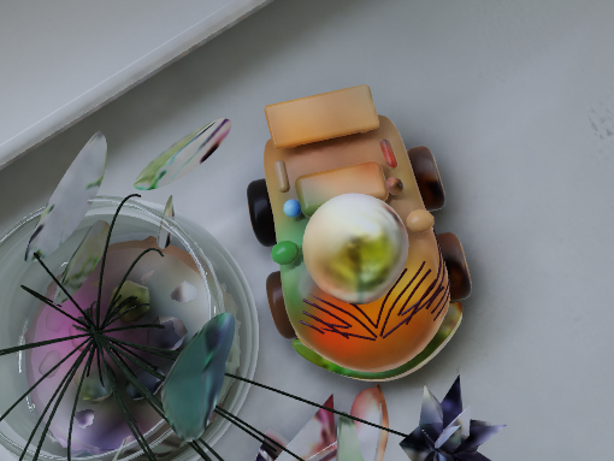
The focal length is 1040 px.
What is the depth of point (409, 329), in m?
0.435
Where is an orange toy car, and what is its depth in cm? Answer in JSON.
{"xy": [350, 299], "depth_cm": 42.8}
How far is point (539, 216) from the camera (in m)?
0.494
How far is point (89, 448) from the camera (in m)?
0.448
